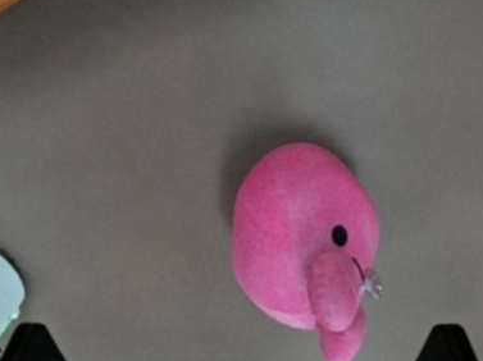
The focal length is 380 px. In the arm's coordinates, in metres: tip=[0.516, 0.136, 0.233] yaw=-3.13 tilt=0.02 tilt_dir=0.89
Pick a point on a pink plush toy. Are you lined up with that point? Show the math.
Pink plush toy: pixel (322, 223)
Spot straight below the gripper: (255, 57)
Gap right in the picture ≈ 0.059 m
Gap up in the picture ≈ -0.117 m
Picture right, in the arm's axes = (cos(yaw), sin(yaw)) = (cos(-3.13), sin(-3.13)) = (-1.000, -0.012)
Picture up, in the arm's axes = (-sin(yaw), cos(yaw)) = (0.012, -1.000)
Move = gap right × picture right + gap up × picture up = 0.059 × (-1.000, -0.012) + (-0.117) × (0.012, -1.000) = (-0.060, 0.116) m
New position = tip + move = (0.516, 0.136) + (-0.060, 0.116) = (0.456, 0.252) m
Length of the move = √((-0.060)² + 0.116²) = 0.131 m
Lined up (within 0.02 m)? 0.131 ≥ 0.02, so no
